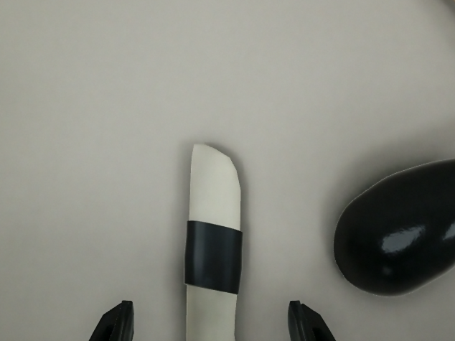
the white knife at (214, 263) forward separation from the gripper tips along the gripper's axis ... 3 centimeters
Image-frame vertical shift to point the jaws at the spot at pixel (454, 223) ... Up
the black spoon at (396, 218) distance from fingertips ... 7 centimeters
